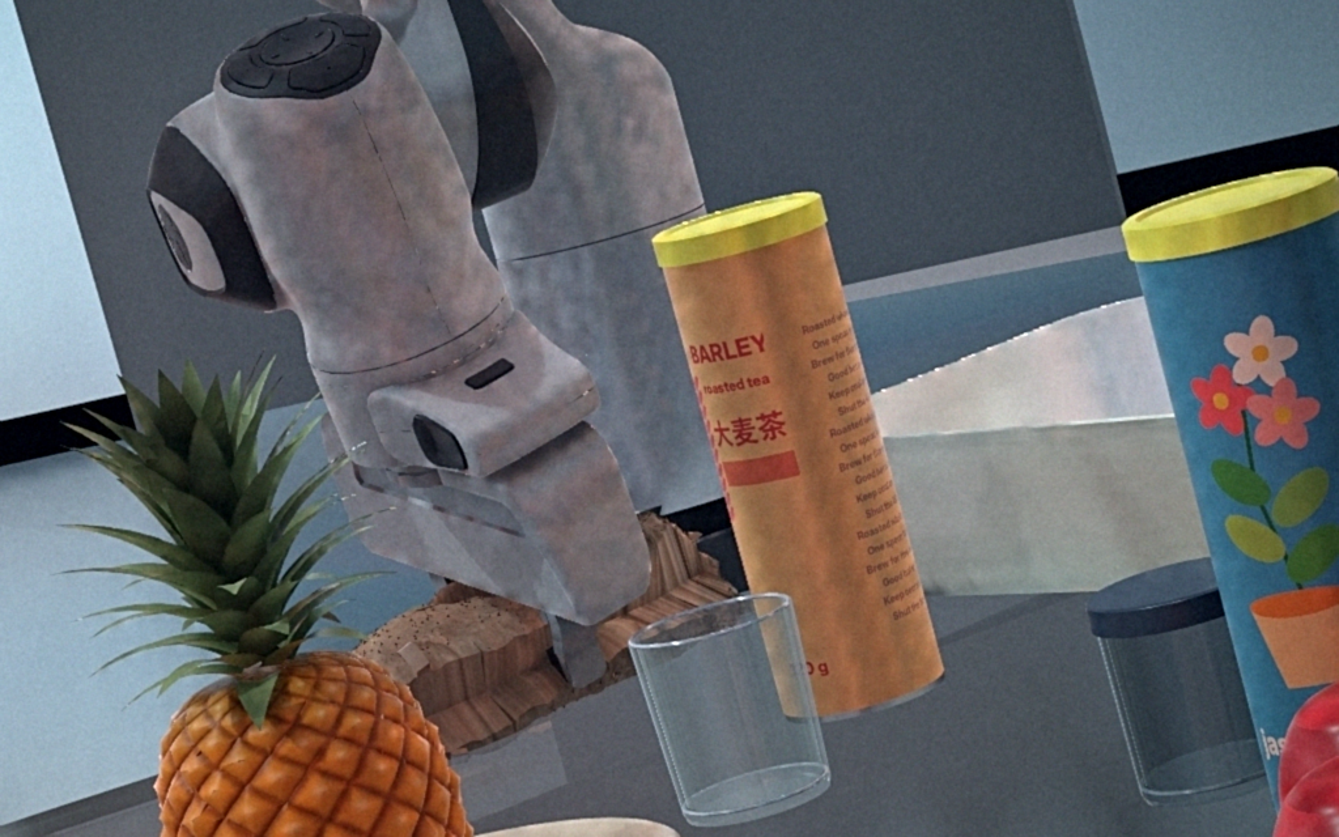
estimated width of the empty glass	0.06 meters.
